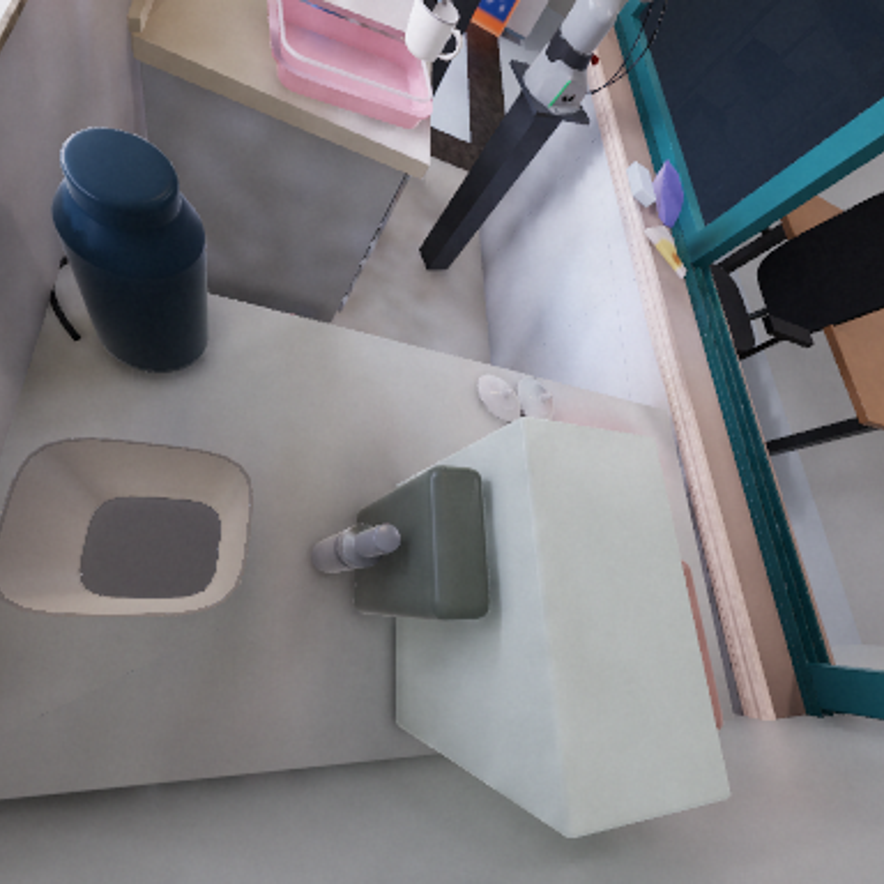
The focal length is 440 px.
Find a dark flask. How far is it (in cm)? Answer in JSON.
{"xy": [127, 279], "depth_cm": 44.1}
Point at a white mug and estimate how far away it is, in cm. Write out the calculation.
Position in the image: (420, 28)
Edges: (408, 31), (458, 31)
Size in pixels = 458 − 408 = 50 px
True size ≈ 8.9 cm
Distance from the camera = focal length × true size ÷ size in pixels = 440 × 8.9 ÷ 50 = 78.3 cm
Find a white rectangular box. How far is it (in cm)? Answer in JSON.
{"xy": [585, 583], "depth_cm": 40.5}
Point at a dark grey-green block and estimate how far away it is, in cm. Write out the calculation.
Position in the image: (433, 516)
Edges: (422, 472), (422, 619)
Size in pixels = 619 − 472 = 147 px
True size ≈ 14.9 cm
Distance from the camera = focal length × true size ÷ size in pixels = 440 × 14.9 ÷ 147 = 44.6 cm
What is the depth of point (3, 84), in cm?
43.8
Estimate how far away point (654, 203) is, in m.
1.338
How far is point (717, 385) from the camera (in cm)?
113.4
